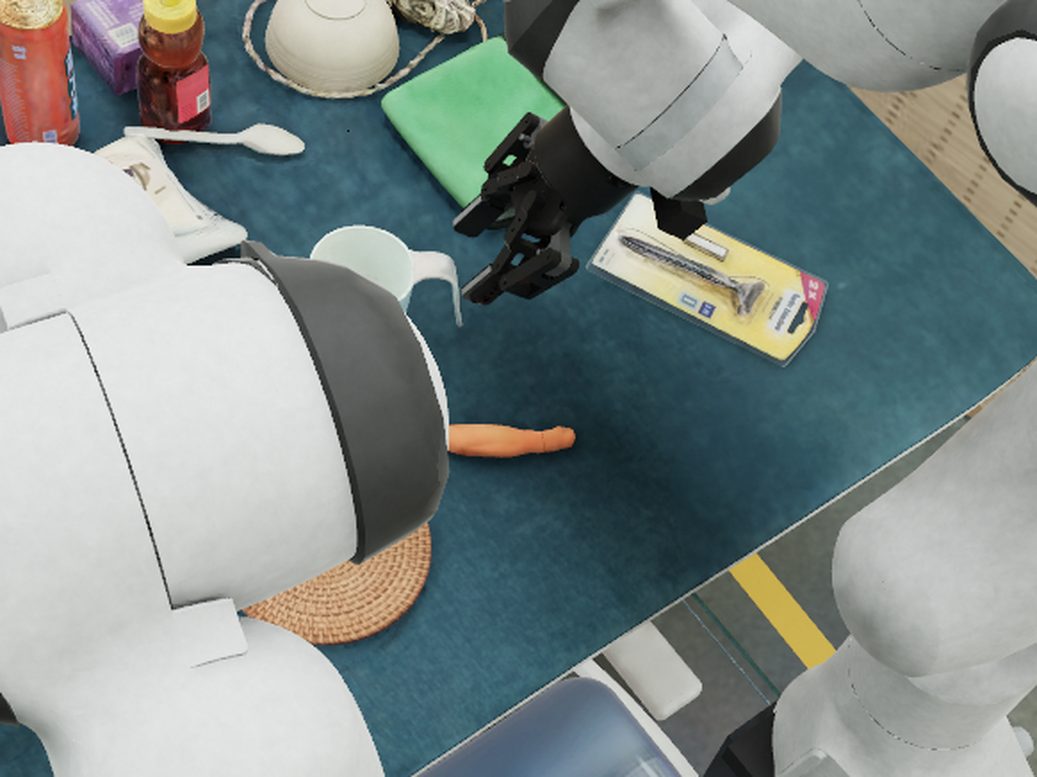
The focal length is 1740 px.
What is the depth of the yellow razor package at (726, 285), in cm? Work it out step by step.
True size ≈ 19.4 cm
Edge pixels: (609, 228), (815, 329)
Apparent size = √((815 - 609)² + (329 - 228)²) = 229 px
Depth = focal length × true size / apparent size = 1740 × 19.4 / 229 = 147.4 cm
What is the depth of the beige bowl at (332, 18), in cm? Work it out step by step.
True size ≈ 11.3 cm
Edge pixels: (265, 32), (396, 32)
Apparent size = 396 - 265 = 131 px
Depth = focal length × true size / apparent size = 1740 × 11.3 / 131 = 150.1 cm
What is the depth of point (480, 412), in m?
1.368
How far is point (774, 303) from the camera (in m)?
1.469
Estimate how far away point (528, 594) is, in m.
1.293
